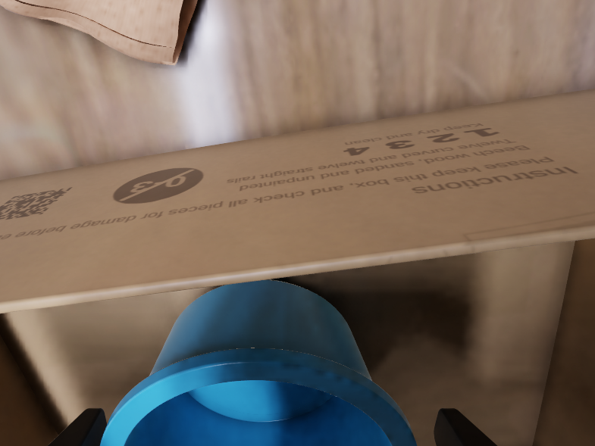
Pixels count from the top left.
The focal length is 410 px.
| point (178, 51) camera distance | 9.7 centimeters. |
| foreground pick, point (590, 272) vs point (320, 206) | Point (320, 206). |
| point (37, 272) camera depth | 6.0 centimeters. |
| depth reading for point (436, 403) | 15.8 centimeters. |
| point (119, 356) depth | 14.0 centimeters. |
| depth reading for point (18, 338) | 13.5 centimeters. |
